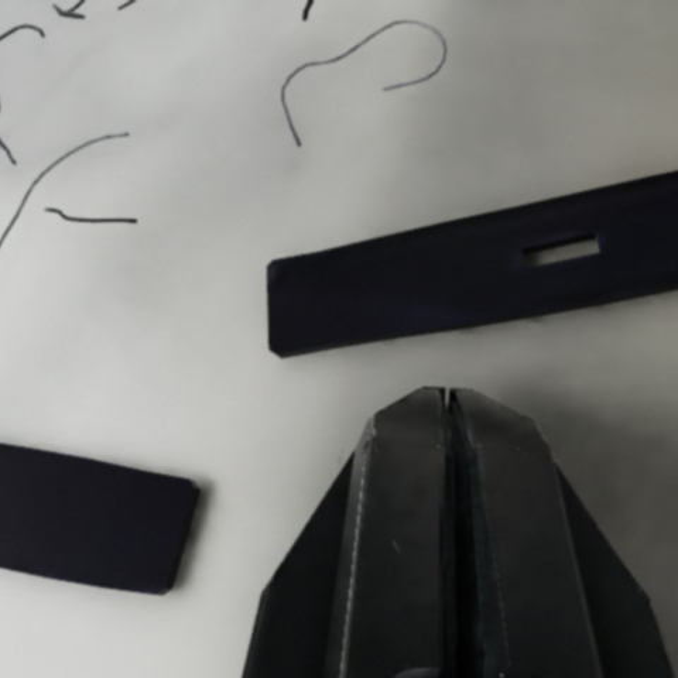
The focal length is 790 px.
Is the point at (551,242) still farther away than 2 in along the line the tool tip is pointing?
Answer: No
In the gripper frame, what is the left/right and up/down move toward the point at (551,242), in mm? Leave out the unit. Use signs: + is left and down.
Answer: [-16, -14]
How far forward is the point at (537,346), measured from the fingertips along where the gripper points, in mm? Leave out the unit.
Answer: 14
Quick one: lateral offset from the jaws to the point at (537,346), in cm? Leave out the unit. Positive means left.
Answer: -1.4
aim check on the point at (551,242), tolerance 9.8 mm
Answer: No
